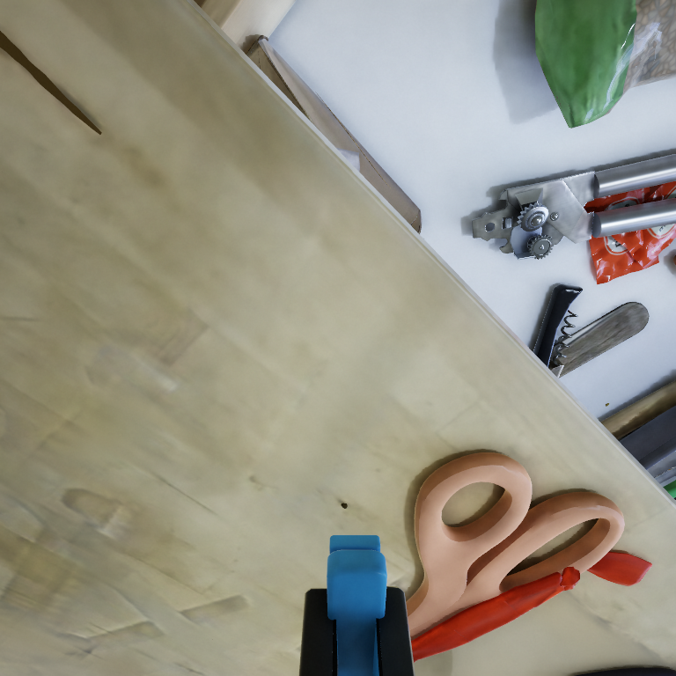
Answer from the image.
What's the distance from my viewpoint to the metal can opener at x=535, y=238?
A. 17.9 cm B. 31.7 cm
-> B
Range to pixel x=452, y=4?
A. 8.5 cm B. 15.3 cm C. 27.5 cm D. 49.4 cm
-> C
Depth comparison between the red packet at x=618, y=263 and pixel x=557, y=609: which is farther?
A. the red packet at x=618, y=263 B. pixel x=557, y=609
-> A
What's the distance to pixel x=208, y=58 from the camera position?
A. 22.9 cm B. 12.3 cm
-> B
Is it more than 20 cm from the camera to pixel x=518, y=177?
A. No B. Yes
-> B
